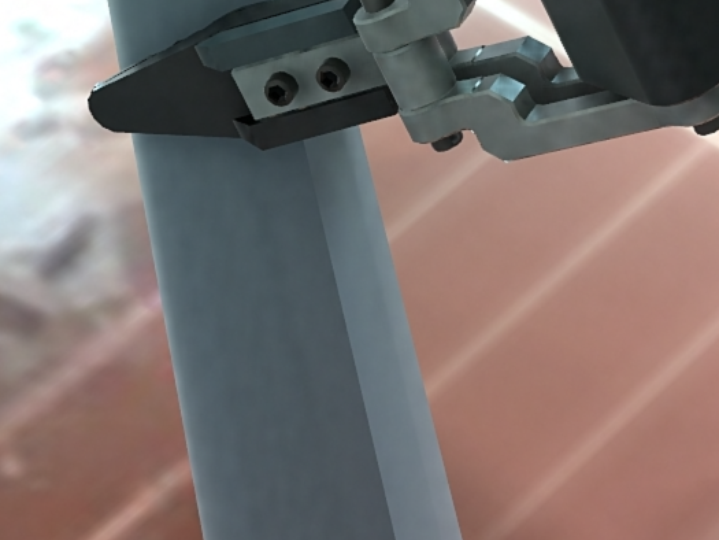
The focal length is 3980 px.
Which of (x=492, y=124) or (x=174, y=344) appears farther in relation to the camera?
(x=174, y=344)

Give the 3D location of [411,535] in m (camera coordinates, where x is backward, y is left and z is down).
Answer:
(-0.714, -0.009, 0.048)

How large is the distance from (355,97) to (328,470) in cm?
8.8

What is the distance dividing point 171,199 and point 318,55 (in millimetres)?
54

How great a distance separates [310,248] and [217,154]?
0.95 inches

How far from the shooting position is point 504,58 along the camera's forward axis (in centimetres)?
62.6

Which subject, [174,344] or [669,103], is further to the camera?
[174,344]

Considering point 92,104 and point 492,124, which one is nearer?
point 492,124

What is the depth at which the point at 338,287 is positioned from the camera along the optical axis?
683 millimetres

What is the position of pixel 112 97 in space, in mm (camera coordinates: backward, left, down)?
(-666, 41, -29)

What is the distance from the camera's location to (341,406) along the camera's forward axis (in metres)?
0.694

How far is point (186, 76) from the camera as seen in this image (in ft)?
2.146

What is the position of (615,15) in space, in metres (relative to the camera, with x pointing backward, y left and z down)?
(-0.592, -0.038, -0.038)

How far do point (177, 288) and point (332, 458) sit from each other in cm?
4.1

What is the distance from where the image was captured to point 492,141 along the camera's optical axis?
620 millimetres

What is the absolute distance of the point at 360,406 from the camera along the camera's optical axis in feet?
2.278

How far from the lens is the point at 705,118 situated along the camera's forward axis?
599 mm

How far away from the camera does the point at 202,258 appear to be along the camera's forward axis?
0.681 m

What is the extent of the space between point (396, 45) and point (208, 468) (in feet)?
0.400

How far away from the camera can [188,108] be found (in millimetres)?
658

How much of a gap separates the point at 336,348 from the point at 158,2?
72 millimetres
